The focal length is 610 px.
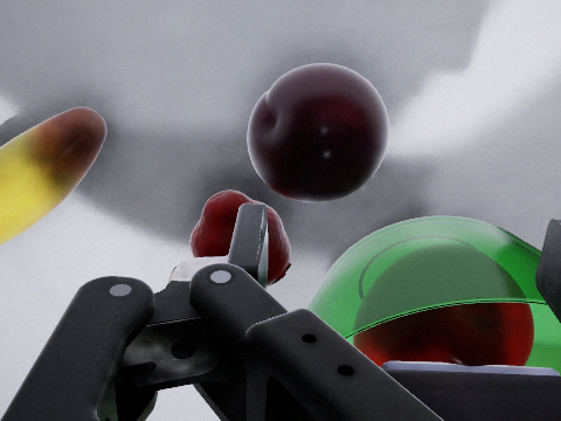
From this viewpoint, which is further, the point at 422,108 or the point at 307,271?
the point at 307,271

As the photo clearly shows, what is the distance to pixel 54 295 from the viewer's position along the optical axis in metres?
0.323

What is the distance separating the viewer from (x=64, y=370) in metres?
0.093

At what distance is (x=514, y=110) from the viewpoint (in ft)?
0.823

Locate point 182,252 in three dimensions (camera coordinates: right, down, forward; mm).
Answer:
(-49, 21, 303)

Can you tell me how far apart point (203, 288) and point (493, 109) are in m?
0.179

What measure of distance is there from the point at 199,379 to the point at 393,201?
17.9 cm

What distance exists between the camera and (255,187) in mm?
277

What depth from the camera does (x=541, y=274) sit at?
16.4 centimetres

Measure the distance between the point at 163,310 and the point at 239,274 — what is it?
16mm

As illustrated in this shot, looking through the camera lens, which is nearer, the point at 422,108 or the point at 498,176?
the point at 422,108

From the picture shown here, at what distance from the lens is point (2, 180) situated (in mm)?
235

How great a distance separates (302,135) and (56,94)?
109 millimetres

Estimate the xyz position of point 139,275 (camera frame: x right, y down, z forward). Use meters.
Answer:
(-0.072, 0.033, 0.313)

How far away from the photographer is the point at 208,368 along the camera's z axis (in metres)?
0.121

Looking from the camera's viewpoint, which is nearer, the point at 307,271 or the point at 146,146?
the point at 146,146

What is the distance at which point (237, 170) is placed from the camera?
10.66 inches
